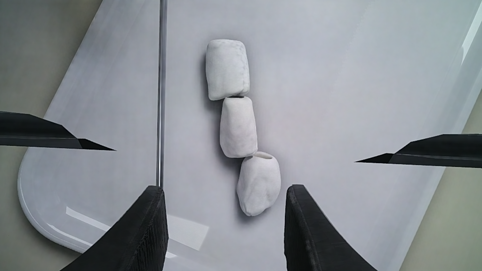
How much does the wrist need to advance for the fingertips to be even with the metal skewer @ [162, 83]? (in millimeters) Number only.
Answer:
23
Straight-line distance, gripper fingertips to point [401, 165]? (in millimeters) Number only.
Answer:
129
If the end effector should aim straight at the metal skewer @ [162, 83], what in-plane move is needed? (in millimeters) Number only. Use signs: + is right and down.
Answer:
(-22, -35)
Q: in the gripper frame, how should the end effector translate to align with point [385, 229]? (in millimeters) Number only. Count right and down as positive.
Answer:
(84, 66)
Does the end effector have to travel left to line up with point [172, 177]? Answer yes or no.
Answer:
Yes.
